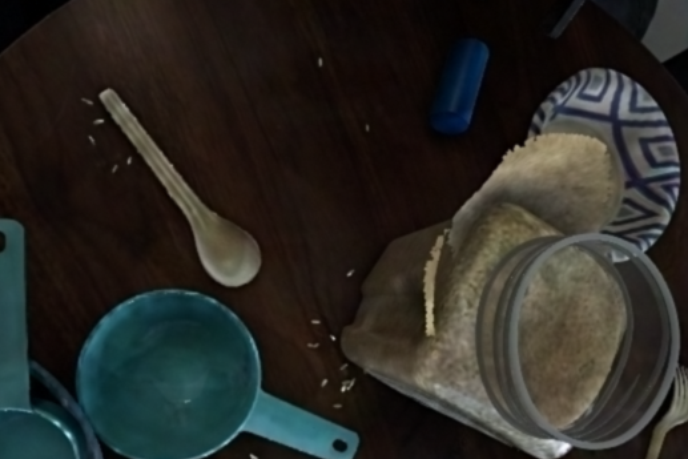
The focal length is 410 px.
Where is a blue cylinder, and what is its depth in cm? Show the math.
Location: (459, 61)
Edge pixels: (440, 80), (477, 91)
Size in pixels = sqrt((477 - 440)^2 + (91 - 80)^2) = 39 px
Real size ≈ 2.8 cm
Distance from the camera = focal length * real size / size in pixels = 410 * 2.8 / 39 = 29.4 cm
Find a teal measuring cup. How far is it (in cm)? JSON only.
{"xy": [156, 390], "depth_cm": 25.9}
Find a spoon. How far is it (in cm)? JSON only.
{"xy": [237, 262], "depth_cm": 27.6}
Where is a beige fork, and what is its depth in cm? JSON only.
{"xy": [678, 402], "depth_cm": 36.1}
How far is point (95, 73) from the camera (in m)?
0.257
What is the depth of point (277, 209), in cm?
28.6
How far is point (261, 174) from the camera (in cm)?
28.3
